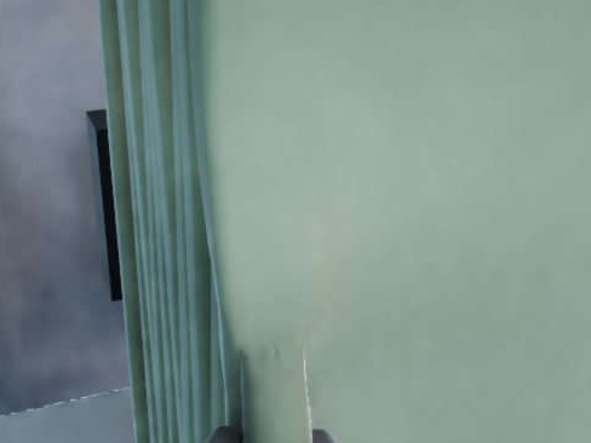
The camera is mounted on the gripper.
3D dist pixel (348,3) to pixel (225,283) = 3.8cm
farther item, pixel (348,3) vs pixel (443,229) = pixel (443,229)
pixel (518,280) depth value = 14.0cm
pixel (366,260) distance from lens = 11.5cm
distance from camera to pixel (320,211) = 10.8cm
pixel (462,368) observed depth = 14.4cm
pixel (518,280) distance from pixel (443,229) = 2.2cm
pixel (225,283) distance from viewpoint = 10.3cm
